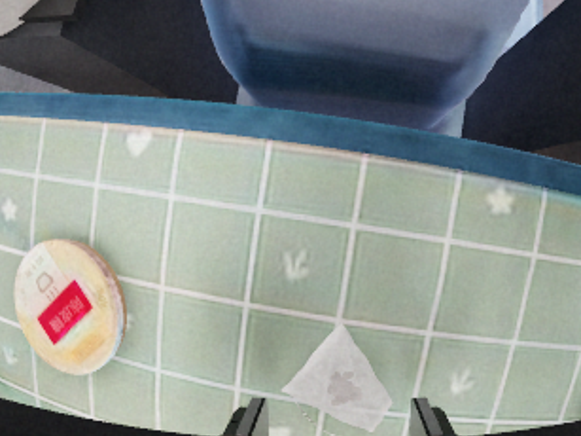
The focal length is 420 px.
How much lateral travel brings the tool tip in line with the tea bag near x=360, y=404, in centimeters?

Around 1.1 centimeters right.

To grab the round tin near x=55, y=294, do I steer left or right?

Should be left.

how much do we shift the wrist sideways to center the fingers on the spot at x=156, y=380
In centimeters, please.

About 10.7 centimeters left, I think.

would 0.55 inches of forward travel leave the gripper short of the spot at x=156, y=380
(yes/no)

yes

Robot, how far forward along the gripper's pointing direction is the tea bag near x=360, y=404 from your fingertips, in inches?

Around 0.6 inches to go.

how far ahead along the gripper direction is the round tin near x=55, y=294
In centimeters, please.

2.0 centimeters from the fingertips.

